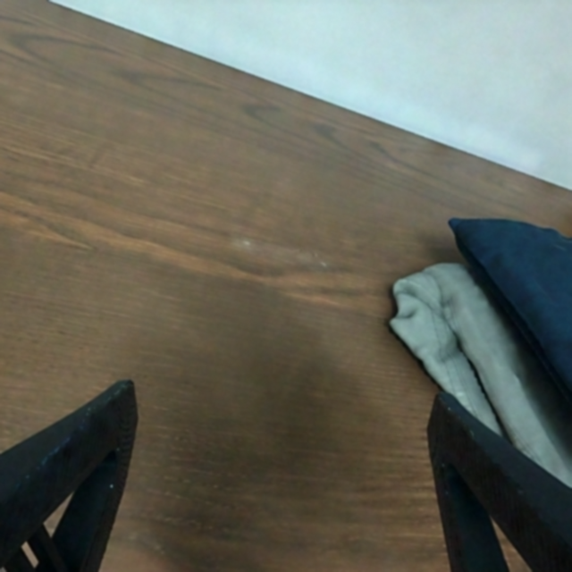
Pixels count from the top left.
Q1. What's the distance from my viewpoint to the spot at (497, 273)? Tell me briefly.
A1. From where the picture was taken, the spot at (497, 273) is about 28.2 cm away.

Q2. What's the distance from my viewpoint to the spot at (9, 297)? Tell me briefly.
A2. From where the picture was taken, the spot at (9, 297) is about 23.8 cm away.

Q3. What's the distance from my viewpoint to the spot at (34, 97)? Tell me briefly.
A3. From where the picture was taken, the spot at (34, 97) is about 35.4 cm away.

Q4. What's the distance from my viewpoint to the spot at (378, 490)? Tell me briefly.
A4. From where the picture was taken, the spot at (378, 490) is about 24.0 cm away.

